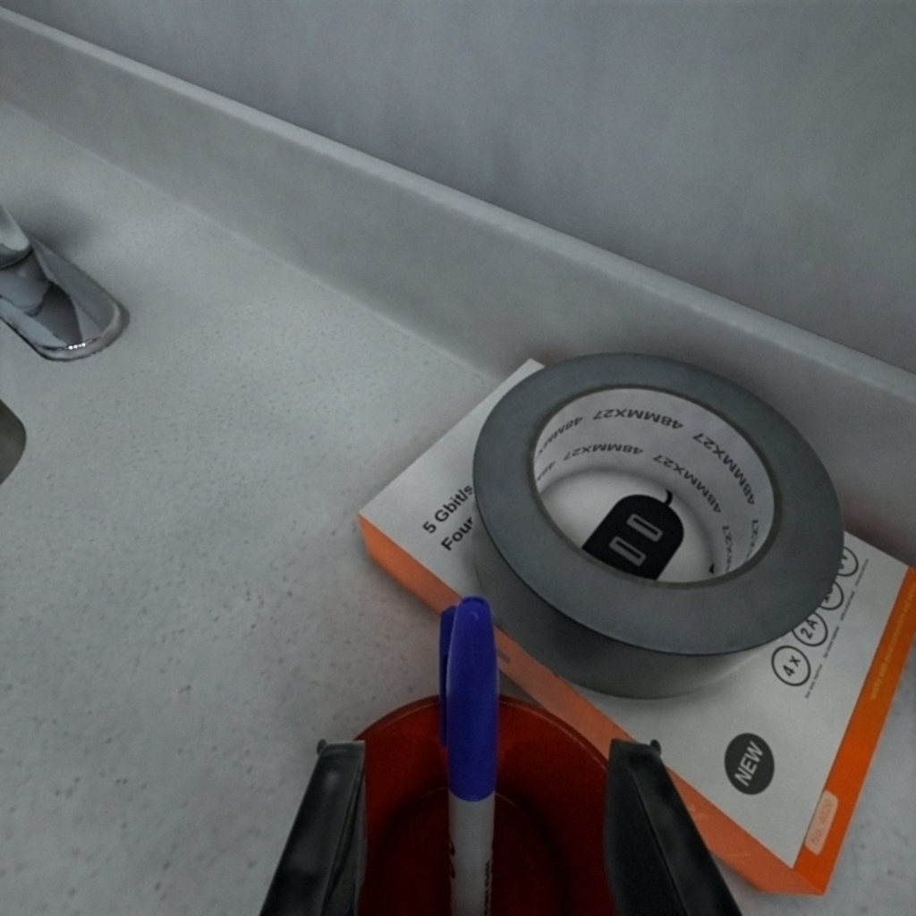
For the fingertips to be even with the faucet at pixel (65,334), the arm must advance 0.280 m.
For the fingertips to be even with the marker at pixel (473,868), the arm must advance 0.039 m.
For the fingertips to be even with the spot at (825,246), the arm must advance 0.123 m.
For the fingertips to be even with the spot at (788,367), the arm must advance 0.135 m.
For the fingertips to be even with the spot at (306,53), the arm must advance 0.247 m.
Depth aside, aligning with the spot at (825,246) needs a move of 0.123 m right and 0.106 m up.
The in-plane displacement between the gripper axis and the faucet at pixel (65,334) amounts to 0.258 m left and 0.081 m up.
